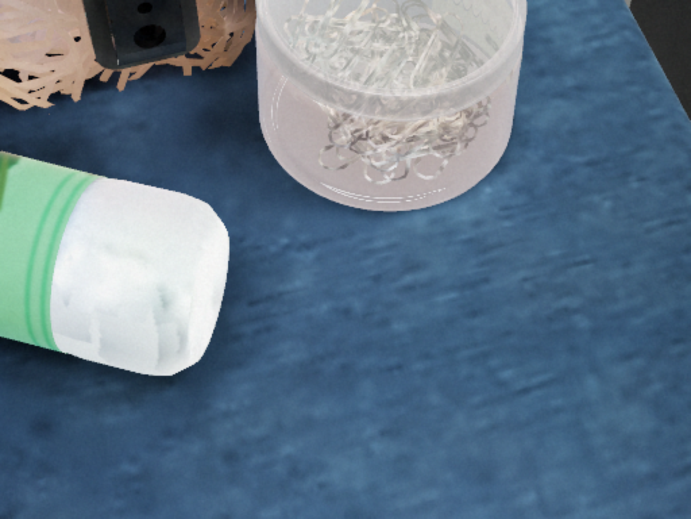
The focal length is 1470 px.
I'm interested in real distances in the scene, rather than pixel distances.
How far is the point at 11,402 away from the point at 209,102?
88 millimetres

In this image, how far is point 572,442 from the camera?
0.973ft

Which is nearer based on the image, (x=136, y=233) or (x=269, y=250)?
(x=136, y=233)

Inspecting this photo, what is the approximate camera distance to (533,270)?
32.0 cm

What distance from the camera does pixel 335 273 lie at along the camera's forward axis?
320 mm

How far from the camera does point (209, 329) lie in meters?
0.306

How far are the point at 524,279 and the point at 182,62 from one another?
0.097m

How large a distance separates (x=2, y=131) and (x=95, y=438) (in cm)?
8.5

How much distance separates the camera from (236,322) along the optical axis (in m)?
0.313

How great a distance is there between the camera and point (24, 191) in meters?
0.287

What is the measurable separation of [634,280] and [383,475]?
0.072 m

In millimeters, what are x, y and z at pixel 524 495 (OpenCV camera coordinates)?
(35, 46, 290)

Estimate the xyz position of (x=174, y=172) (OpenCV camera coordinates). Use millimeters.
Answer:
(-39, -20, 336)

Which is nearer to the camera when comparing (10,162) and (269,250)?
(10,162)

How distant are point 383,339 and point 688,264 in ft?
0.228

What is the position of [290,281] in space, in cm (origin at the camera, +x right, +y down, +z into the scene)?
(-1.2, 0.5, 31.9)

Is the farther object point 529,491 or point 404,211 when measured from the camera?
point 404,211

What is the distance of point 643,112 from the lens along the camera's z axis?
0.345 m

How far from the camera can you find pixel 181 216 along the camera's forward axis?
0.285m

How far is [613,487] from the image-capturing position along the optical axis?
11.46 inches

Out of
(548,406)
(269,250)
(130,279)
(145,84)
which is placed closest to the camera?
(130,279)

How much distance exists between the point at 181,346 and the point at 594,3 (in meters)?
0.146

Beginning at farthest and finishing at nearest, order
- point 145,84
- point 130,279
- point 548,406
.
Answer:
point 145,84, point 548,406, point 130,279
